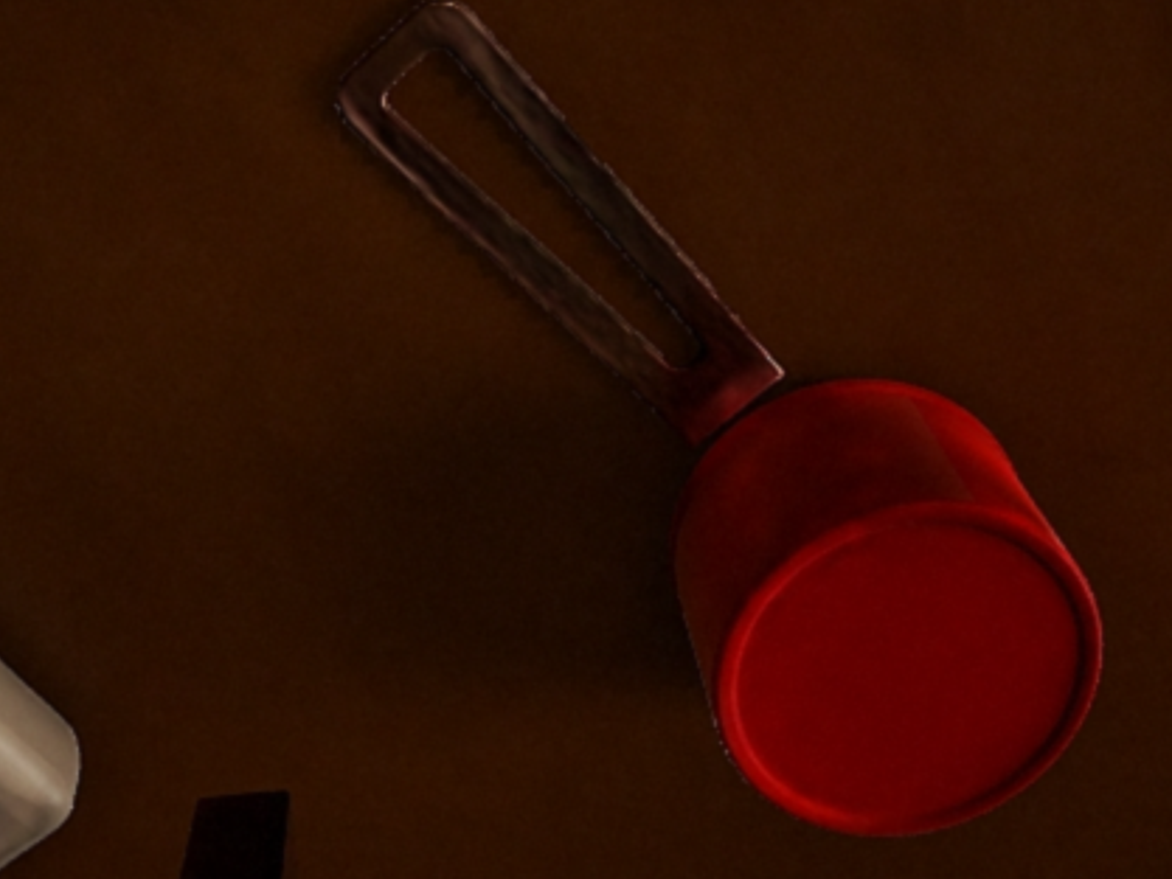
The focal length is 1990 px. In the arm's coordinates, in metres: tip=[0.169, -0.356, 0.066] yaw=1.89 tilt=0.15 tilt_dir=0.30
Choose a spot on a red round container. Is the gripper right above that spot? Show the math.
Red round container: pixel (942, 610)
Spot straight below the gripper: (642, 329)
Error right in the picture ≈ 0.032 m
Error up in the picture ≈ -0.025 m
Picture right, in the arm's axes = (cos(yaw), sin(yaw)) = (cos(1.89), sin(1.89)) = (-0.314, 0.949)
Picture up, in the arm's axes = (-sin(yaw), cos(yaw)) = (-0.949, -0.314)
Move = error right × picture right + error up × picture up = 0.032 × (-0.314, 0.949) + (-0.025) × (-0.949, -0.314) = (0.014, 0.038) m
New position = tip + move = (0.169, -0.356) + (0.014, 0.038) = (0.183, -0.318) m
Length of the move = √(0.014² + 0.038²) = 0.040 m
Lined up (within 0.02 m)? 0.040 ≥ 0.02, so no
